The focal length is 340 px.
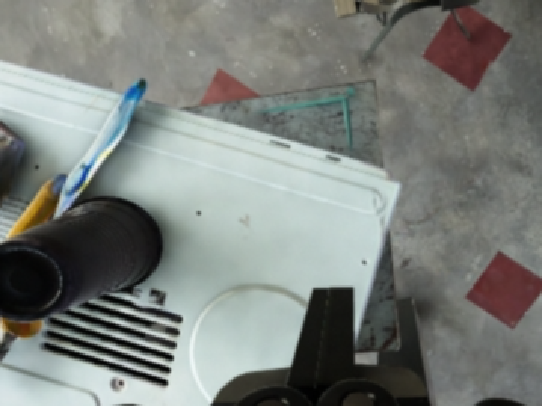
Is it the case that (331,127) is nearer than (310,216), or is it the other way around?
(310,216)

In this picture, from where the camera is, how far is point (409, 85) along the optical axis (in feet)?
4.06

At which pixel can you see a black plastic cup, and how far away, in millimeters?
(101,231), 261 millimeters

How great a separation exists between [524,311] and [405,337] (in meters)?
0.59

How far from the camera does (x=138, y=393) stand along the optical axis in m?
0.33

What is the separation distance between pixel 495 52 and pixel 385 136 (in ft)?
1.65

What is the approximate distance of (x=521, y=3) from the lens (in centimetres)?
107.4

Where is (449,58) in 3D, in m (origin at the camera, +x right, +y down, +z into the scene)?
(0.666, -0.542, 1.179)

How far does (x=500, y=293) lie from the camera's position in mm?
1175

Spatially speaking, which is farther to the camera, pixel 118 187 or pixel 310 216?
pixel 118 187

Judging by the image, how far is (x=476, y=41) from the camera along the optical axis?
114.0cm

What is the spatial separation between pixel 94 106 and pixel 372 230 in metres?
0.25

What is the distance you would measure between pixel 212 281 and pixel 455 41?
1.31 m

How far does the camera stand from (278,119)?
0.60 m

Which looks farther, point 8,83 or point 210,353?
point 8,83

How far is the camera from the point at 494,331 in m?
1.19

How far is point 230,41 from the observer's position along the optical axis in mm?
1460

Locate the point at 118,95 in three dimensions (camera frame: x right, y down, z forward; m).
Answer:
(-0.115, -0.086, 0.324)
